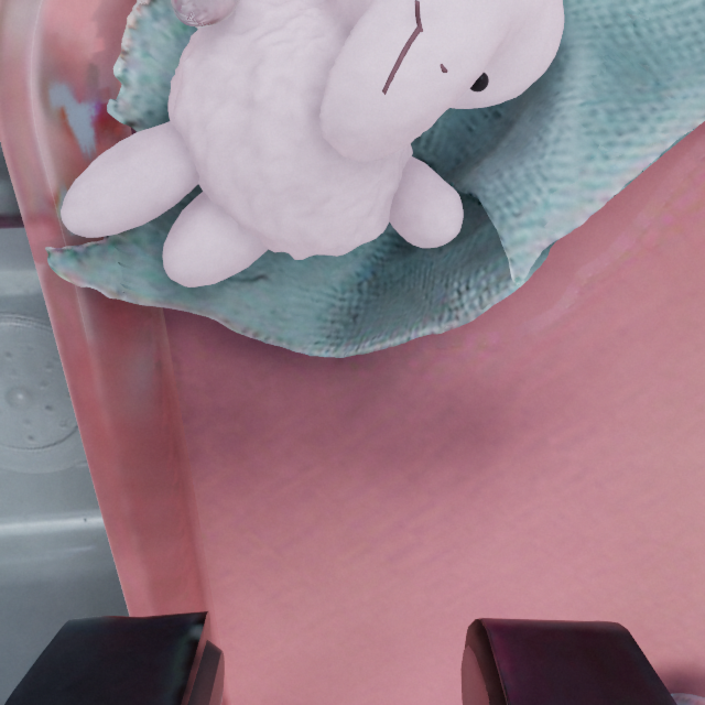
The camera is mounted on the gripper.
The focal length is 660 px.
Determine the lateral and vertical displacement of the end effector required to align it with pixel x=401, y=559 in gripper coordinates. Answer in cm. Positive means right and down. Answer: [1.5, 1.9]
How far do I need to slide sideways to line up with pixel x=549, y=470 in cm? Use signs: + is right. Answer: 5.4
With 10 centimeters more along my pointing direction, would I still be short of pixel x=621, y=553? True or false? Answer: false
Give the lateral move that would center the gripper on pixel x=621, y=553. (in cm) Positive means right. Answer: 8.0
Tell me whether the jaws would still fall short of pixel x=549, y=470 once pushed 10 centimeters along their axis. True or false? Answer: false
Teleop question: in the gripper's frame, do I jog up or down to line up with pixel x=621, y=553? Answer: down
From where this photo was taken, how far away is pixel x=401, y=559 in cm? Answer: 18.8
